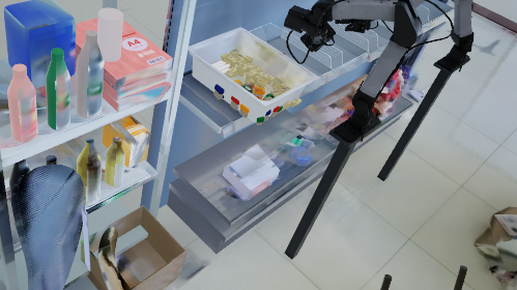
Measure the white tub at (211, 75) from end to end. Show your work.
Real span ≈ 35.8 cm
Edge pixels: (207, 40), (290, 102)
Span in pixels = √((290 − 207)² + (102 − 40)²) = 104 px
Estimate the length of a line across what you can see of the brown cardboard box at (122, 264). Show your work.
Real span ≈ 33.9 cm
Edge pixels: (94, 285), (168, 232)
Span in pixels = √((168 − 94)² + (285 − 232)²) = 91 px
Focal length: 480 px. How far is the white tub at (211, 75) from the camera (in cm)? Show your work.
Depth = focal length × real span ÷ span in pixels = 480 × 35.8 ÷ 104 = 165.2 cm
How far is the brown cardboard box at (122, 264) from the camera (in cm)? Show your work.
Depth = focal length × real span ÷ span in pixels = 480 × 33.9 ÷ 91 = 178.8 cm
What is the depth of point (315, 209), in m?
1.891
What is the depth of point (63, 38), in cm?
137.3
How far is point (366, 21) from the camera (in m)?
1.823
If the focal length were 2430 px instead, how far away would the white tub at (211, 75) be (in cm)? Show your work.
Depth = focal length × real span ÷ span in pixels = 2430 × 35.8 ÷ 104 = 836.5 cm
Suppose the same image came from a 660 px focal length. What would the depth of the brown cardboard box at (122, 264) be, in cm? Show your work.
Depth = focal length × real span ÷ span in pixels = 660 × 33.9 ÷ 91 = 245.9 cm
